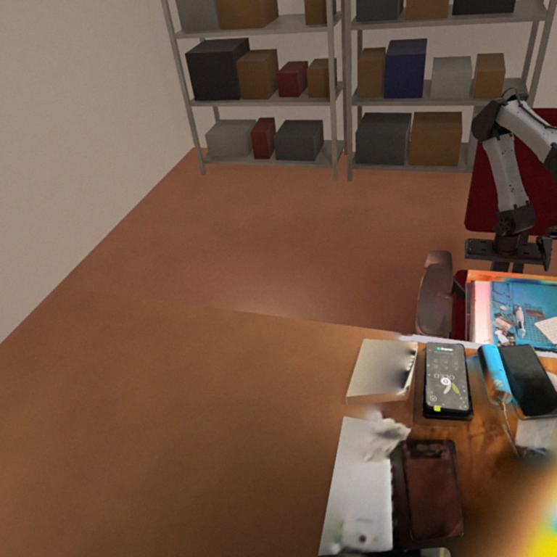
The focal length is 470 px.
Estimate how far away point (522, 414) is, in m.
0.847
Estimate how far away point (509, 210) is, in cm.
124.3
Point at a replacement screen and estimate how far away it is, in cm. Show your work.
Position in the image: (444, 359)
Edges: (426, 376), (465, 375)
Span in the image = √((465 - 426)² + (376 - 375)²) = 39 px
Actual span ≈ 7.4 cm
Distance = focal length × actual span / span in the image = 470 × 7.4 / 39 = 89.2 cm
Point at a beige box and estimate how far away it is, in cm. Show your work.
Position in the image: (386, 363)
Edges: (353, 371), (412, 375)
Span in the image = √((412 - 353)² + (375 - 371)²) = 59 px
Actual span ≈ 11.3 cm
Distance = focal length × actual span / span in the image = 470 × 11.3 / 59 = 90.0 cm
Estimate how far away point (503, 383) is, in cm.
86.7
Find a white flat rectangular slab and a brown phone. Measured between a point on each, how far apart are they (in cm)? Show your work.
White flat rectangular slab: pixel (371, 513), depth ≈ 74.8 cm
Brown phone: pixel (429, 503), depth ≈ 74.4 cm
Difference in the image plane ≈ 9.3 cm
Depth difference = 74.8 - 74.4 = 0.4 cm
Total distance = √(difference in the image plane² + depth difference²) = √(9.3² + 0.4²) = 9.3 cm
